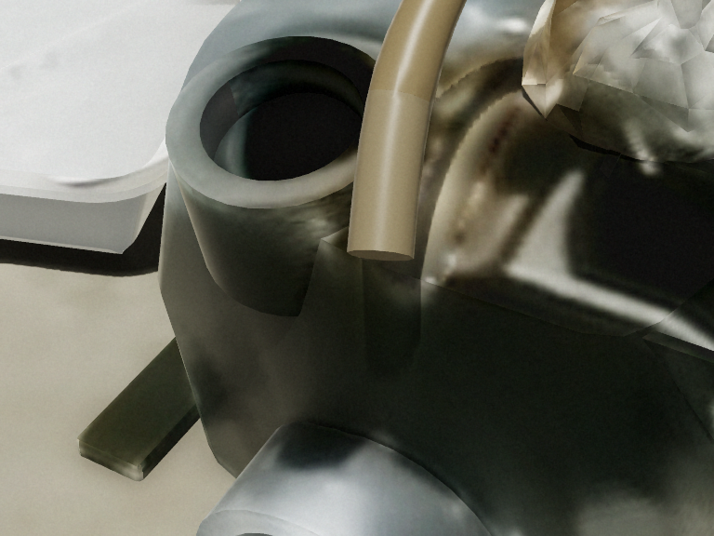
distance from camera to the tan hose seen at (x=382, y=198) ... 294 mm
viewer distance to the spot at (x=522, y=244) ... 318 mm
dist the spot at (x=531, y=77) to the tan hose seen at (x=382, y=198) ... 68 mm
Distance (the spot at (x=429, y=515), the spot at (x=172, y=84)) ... 349 mm
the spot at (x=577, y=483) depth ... 322 mm
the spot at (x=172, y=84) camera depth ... 642 mm
